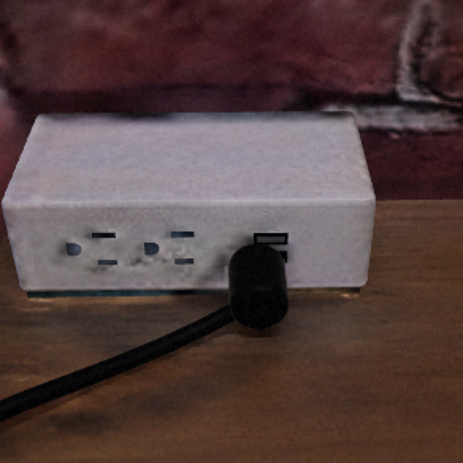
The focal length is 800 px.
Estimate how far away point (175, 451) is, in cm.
26.3
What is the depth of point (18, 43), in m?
0.354
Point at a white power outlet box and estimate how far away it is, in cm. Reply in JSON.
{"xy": [252, 175], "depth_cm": 30.7}
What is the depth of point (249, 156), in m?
0.318
